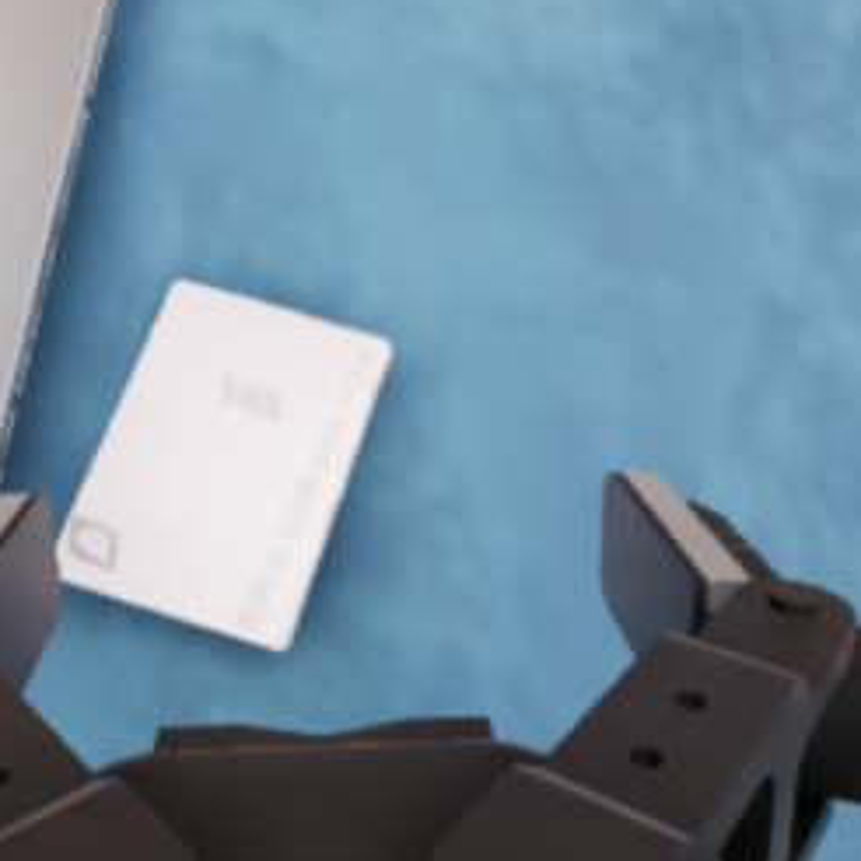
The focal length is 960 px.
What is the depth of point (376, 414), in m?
0.237
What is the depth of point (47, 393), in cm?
23.7
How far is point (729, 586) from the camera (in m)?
0.110
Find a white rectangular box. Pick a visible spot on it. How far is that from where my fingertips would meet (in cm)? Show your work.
Where the fingertips would meet: pixel (328, 524), depth ≈ 15.5 cm
White rectangular box: pixel (183, 530), depth ≈ 21.0 cm
Ahead = object depth - fingertip depth = 21.0 - 15.5 = 5.5 cm
Right of the fingertips ≈ -3.1 cm
Down from the fingertips ≈ 1.0 cm
Total distance = √(ahead² + right² + down²) = √(5.5² + (-3.1)² + 1.0²) = 6.4 cm
